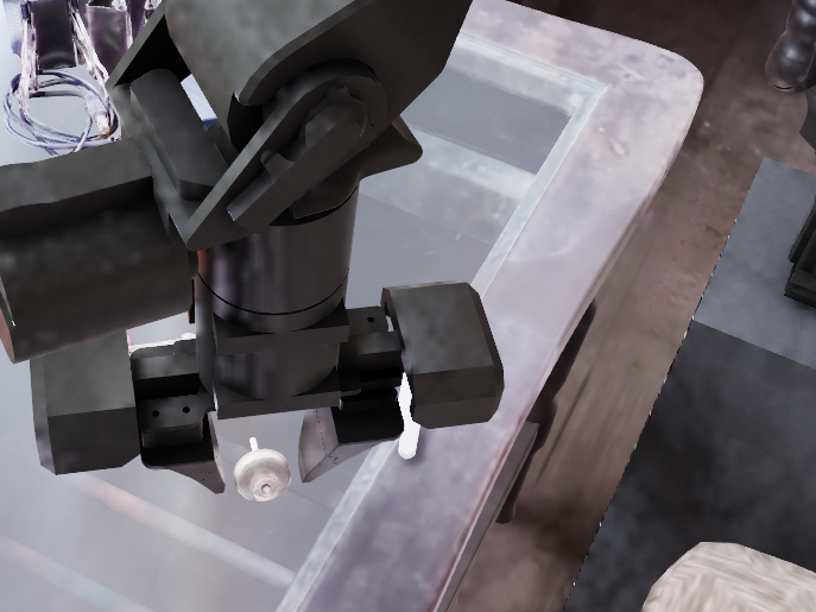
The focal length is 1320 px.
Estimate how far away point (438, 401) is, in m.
0.524
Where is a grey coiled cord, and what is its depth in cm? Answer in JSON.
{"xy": [94, 102], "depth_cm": 73.2}
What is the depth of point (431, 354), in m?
0.527
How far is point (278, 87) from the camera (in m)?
0.372
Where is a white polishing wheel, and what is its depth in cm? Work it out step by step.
Pixel: (253, 468)
Endpoints: (238, 461), (287, 488)
Size in the image = √((287 - 238)² + (488 - 461)²) = 56 px
Physical size ≈ 2.6 cm
Depth = focal length × physical size / size in the image = 1320 × 2.6 / 56 = 61.3 cm
